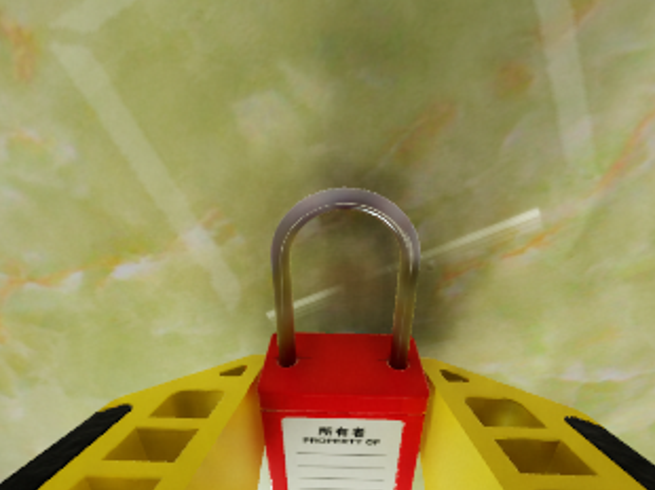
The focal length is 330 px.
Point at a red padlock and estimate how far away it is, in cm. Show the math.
Position in the image: (353, 440)
Endpoints: (268, 349), (417, 349)
Size in the image = 417 − 268 = 149 px
Real size ≈ 3.7 cm
Depth = focal length × real size ÷ size in the image = 330 × 3.7 ÷ 149 = 8.2 cm
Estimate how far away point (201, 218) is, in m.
0.088
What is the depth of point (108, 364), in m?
0.113
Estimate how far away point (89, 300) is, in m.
0.102
